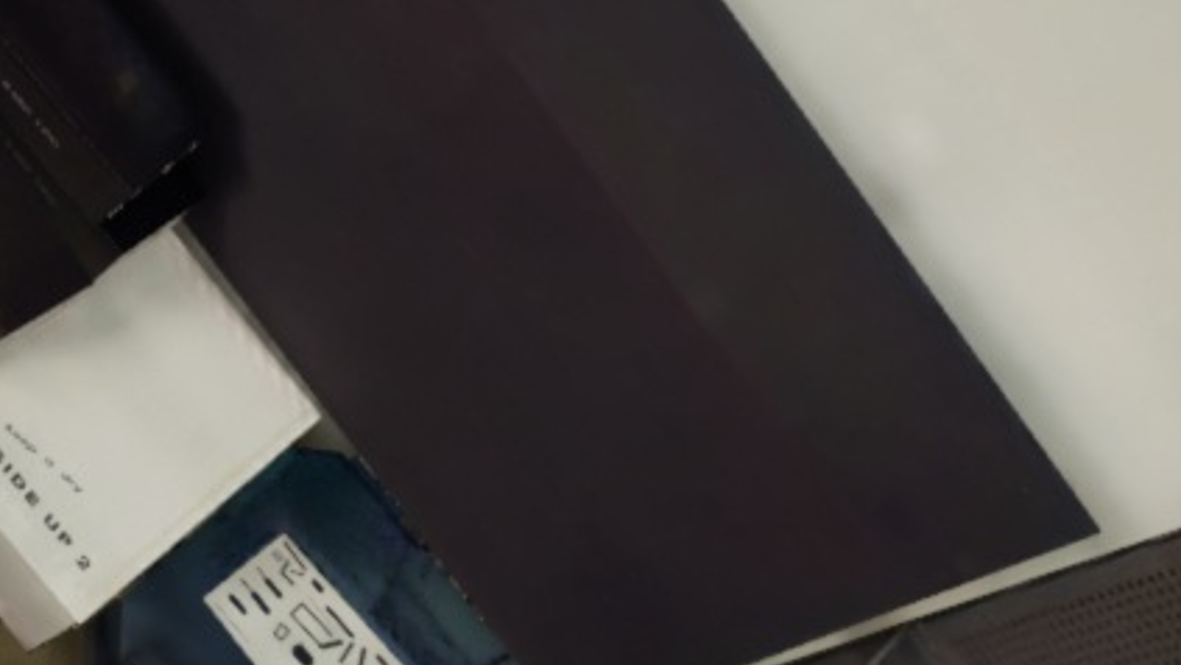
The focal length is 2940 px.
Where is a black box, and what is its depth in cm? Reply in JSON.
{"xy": [40, 15], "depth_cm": 205.6}
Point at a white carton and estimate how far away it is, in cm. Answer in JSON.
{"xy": [43, 490], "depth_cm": 214.3}
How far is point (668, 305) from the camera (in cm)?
194.2
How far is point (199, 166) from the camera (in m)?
2.186
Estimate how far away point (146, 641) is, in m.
2.241
